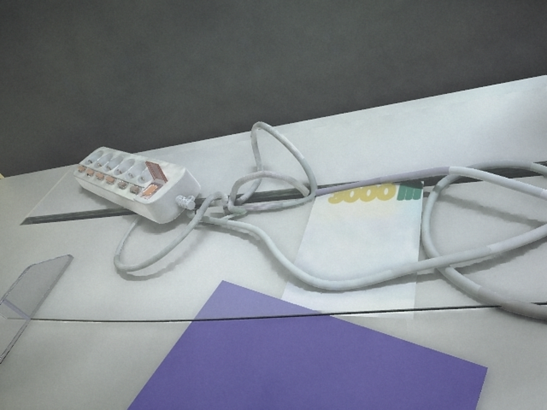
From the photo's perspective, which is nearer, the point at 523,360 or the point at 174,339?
the point at 523,360

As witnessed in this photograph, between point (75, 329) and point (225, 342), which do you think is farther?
point (75, 329)

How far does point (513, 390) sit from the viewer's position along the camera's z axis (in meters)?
0.273

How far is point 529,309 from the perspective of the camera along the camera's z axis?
0.297 meters

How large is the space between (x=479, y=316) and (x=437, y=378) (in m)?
0.059

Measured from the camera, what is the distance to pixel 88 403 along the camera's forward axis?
15.97 inches

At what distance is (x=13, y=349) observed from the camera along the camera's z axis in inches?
20.18

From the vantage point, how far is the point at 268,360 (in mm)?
358

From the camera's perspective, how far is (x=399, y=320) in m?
0.340

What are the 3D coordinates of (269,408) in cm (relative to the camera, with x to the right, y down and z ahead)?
(-0.3, 15.6, 32.7)

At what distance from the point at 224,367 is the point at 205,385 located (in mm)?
21

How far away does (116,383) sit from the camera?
1.343ft

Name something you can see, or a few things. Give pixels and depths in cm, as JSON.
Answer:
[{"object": "light grey cable", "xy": [526, 309], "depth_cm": 29.8}]

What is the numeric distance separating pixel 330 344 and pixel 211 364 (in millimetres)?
110

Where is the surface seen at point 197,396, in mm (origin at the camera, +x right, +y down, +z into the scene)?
(-64, 162, 360)

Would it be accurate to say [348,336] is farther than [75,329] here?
No

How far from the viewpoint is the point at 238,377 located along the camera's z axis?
358 mm

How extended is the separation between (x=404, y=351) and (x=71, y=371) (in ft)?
1.116
